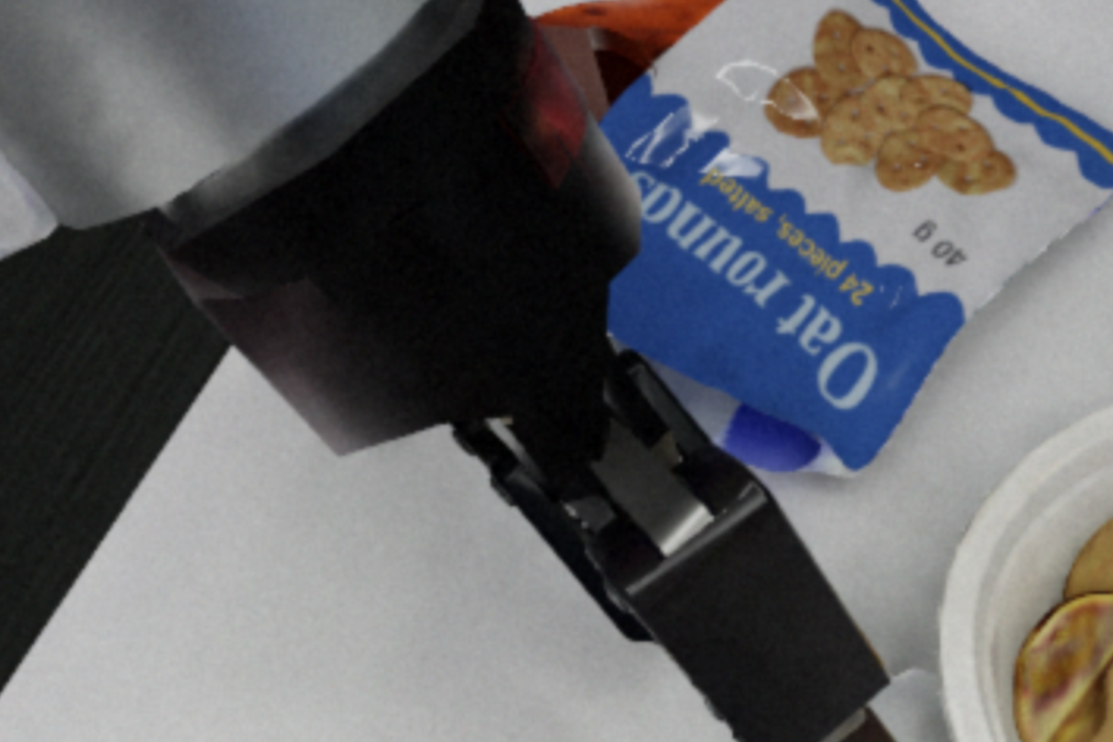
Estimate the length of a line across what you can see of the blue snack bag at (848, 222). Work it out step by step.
Physical size ≈ 12.7 cm
Opposite edges: (663, 55), (963, 326)
Size in the image = sqrt((963 - 663)^2 + (326 - 55)^2) = 404 px
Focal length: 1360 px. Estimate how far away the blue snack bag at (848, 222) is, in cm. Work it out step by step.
Distance from the camera = focal length * physical size / size in the image = 1360 * 12.7 / 404 = 42.8 cm
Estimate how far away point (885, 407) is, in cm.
39.6
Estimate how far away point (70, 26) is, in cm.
17.3
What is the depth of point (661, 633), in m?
0.20
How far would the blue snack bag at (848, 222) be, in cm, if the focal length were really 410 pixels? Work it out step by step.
Distance from the camera = focal length * physical size / size in the image = 410 * 12.7 / 404 = 12.9 cm
